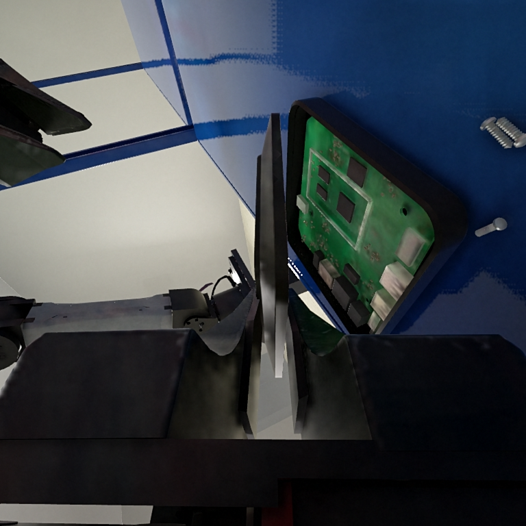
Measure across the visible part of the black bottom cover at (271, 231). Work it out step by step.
Physical size ≈ 12.7 cm
Edge pixels: (271, 113), (271, 366)
Size in pixels = 366 − 113 = 253 px
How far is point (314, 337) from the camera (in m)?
0.08
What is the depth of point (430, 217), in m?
0.09
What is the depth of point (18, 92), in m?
0.23
